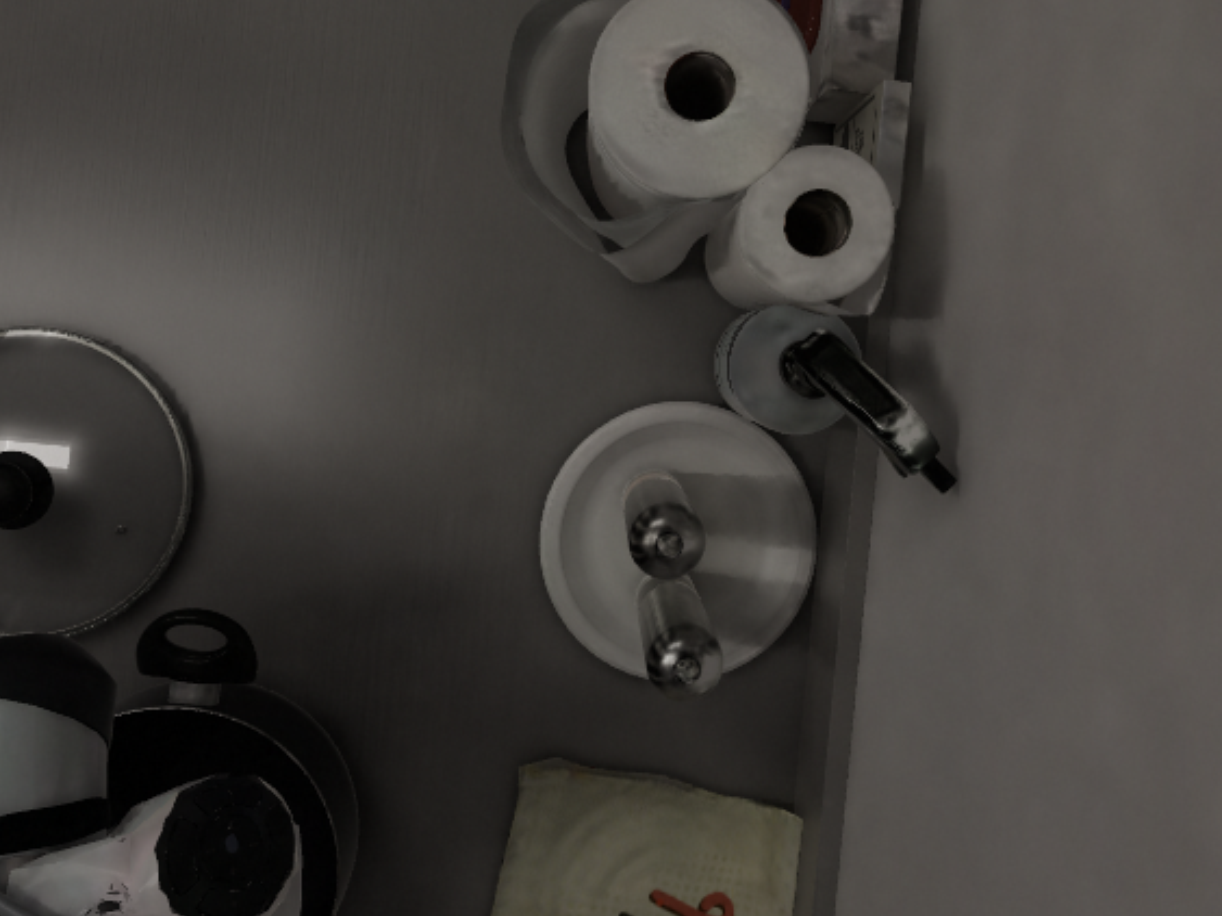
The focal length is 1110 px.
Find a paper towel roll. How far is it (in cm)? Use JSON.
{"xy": [758, 259], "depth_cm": 65.4}
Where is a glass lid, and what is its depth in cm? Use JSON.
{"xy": [16, 450], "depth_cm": 84.4}
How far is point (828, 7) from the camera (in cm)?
85.0
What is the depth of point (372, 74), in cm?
90.2
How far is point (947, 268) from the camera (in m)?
0.717
